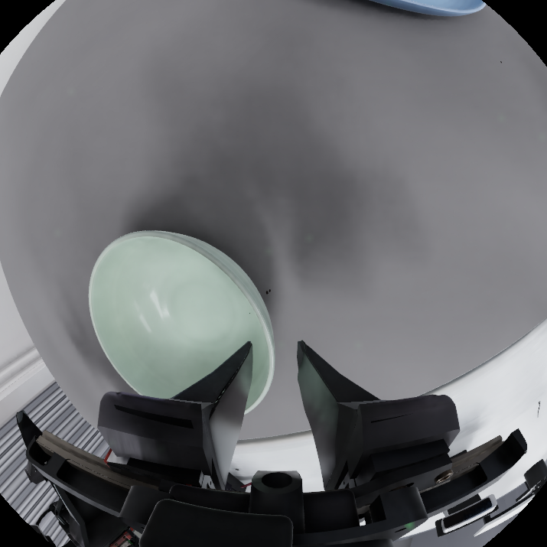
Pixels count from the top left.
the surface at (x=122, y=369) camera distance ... 6 inches.
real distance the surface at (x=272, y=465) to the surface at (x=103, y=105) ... 17 inches.
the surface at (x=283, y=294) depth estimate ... 7 inches.
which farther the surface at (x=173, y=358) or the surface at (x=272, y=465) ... The surface at (x=272, y=465).
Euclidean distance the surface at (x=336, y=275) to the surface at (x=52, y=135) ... 13 inches.
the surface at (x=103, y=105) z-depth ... 6 inches.
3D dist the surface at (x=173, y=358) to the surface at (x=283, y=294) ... 4 inches.
